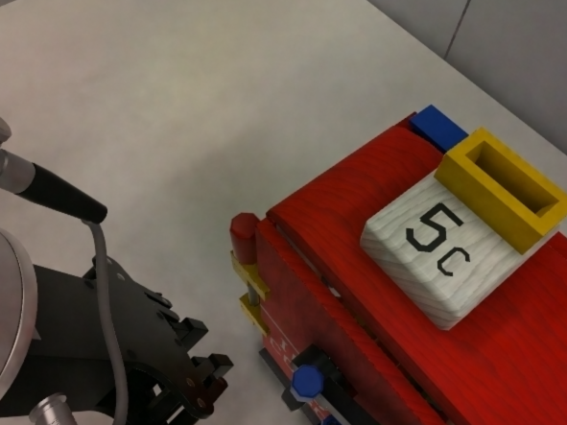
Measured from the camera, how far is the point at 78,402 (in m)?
0.16

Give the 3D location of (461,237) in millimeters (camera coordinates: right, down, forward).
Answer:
(58, 8, 152)

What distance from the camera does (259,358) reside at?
1.250 ft

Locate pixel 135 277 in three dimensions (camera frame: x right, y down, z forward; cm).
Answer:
(-13.0, 5.7, 41.3)

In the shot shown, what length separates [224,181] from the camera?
463 mm

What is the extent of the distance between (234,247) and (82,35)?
0.46 m

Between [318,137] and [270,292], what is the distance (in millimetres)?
286

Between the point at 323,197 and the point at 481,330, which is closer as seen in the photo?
the point at 481,330

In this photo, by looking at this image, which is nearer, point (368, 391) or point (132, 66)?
point (368, 391)

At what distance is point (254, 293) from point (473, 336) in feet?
0.51

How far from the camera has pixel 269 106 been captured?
510mm

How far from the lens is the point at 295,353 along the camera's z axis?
27.3 centimetres

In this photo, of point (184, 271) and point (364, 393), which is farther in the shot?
point (184, 271)

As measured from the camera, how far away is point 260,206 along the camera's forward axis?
45.0 cm

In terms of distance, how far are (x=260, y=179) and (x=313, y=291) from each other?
0.30 m

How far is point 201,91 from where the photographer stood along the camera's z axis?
1.705 ft

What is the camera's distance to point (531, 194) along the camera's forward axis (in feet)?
0.49
